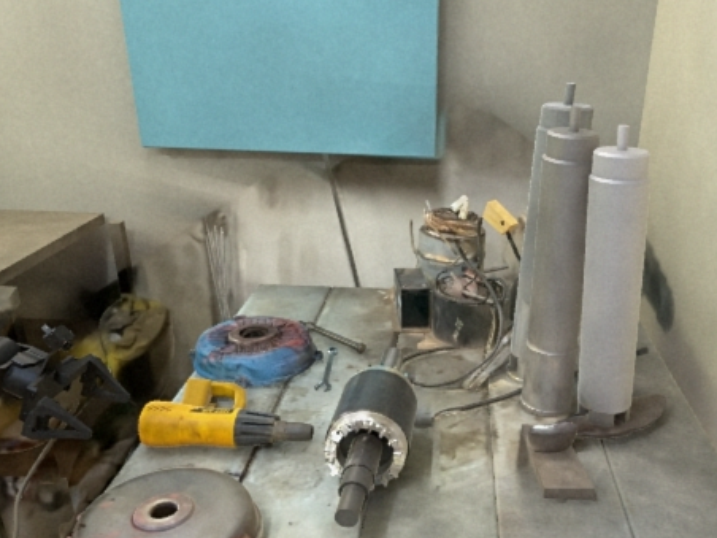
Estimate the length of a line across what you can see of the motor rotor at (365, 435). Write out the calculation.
Actual size ≈ 12.0 cm
Opposite edges: (328, 429), (410, 444)
Apparent size = √((410 - 328)² + (444 - 429)²) = 83 px
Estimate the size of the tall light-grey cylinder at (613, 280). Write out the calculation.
Actual size ≈ 47.9 cm
Opposite edges: (606, 426), (622, 125)
Apparent size = √((622 - 606)² + (426 - 125)²) = 301 px
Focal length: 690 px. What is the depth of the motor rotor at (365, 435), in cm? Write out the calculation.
Distance = focal length × actual size / apparent size = 690 × 12.0 / 83 = 99.8 cm
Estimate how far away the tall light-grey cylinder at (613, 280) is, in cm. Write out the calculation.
Distance = focal length × actual size / apparent size = 690 × 47.9 / 301 = 109.8 cm
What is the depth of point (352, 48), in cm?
201.3
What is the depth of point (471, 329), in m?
1.458
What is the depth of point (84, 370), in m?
1.058
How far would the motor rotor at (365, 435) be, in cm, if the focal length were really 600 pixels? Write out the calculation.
Distance = focal length × actual size / apparent size = 600 × 12.0 / 83 = 86.7 cm
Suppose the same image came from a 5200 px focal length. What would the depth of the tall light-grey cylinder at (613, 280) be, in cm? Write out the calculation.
Distance = focal length × actual size / apparent size = 5200 × 47.9 / 301 = 827.5 cm
